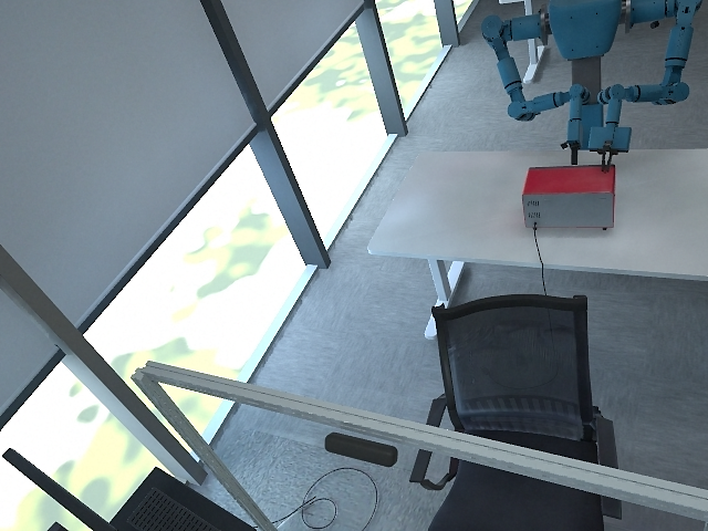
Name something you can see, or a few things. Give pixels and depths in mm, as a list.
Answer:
- toaster oven [592,189]: 2223 mm

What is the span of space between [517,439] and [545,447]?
0.321 feet

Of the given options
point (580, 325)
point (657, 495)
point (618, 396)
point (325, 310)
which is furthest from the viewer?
point (325, 310)

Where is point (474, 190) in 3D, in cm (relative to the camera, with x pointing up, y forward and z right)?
(34.8, 275.1, 55.9)

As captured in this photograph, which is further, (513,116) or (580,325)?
(513,116)

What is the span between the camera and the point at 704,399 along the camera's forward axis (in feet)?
8.12

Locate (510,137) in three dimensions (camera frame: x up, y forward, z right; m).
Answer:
(0.922, 4.263, 1.130)

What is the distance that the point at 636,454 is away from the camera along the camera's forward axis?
2.39 m

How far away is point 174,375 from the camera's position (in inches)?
44.35

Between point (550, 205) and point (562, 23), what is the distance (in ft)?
2.73

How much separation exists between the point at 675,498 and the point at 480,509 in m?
1.29

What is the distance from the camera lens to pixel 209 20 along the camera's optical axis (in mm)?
2751

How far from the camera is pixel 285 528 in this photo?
2587 mm

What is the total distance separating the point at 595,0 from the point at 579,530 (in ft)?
6.65

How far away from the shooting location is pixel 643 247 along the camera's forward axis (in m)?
2.21

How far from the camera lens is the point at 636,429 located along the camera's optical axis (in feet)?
8.08

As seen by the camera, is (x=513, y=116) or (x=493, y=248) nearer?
(x=493, y=248)

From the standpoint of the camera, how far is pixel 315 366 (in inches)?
126.46
